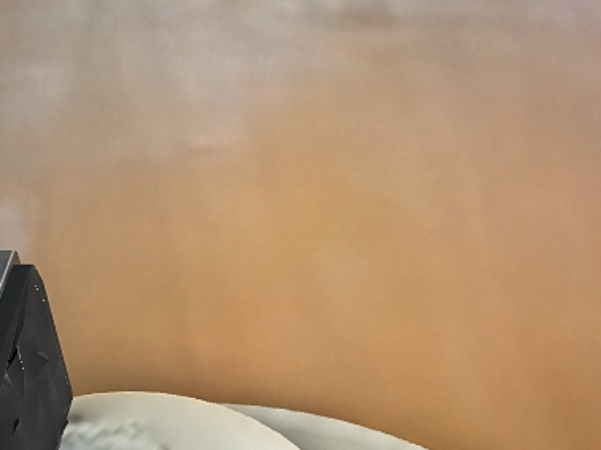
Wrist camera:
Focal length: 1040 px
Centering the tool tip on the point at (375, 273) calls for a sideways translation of 7 millimetres left.
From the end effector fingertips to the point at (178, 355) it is 94 millimetres.
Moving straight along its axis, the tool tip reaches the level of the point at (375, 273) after 62 millimetres.
